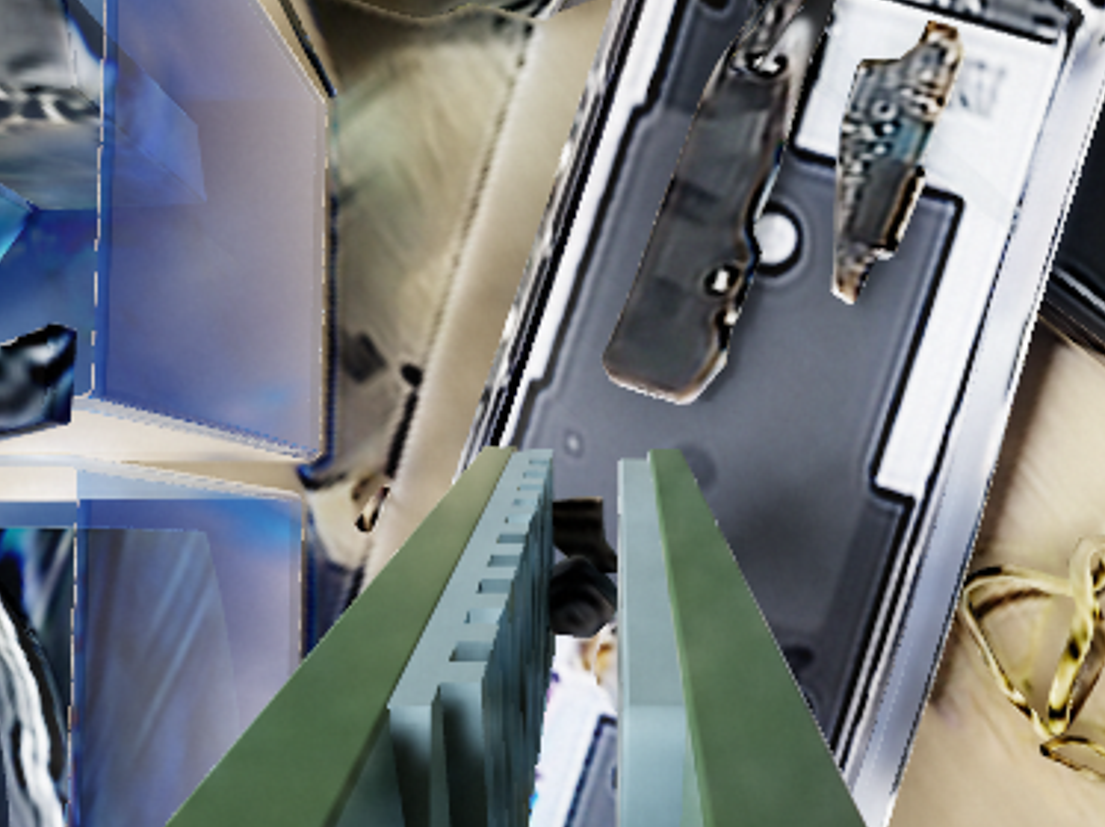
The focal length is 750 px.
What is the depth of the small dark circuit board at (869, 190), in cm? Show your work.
Actual size ≈ 4.2 cm
Endpoints: (836, 294), (919, 35)
Size in pixels = √((919 − 836)² + (294 − 35)²) = 272 px
Depth = focal length × actual size / size in pixels = 750 × 4.2 / 272 = 11.6 cm
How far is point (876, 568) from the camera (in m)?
0.118
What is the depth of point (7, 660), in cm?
8.9
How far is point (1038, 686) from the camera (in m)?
0.132
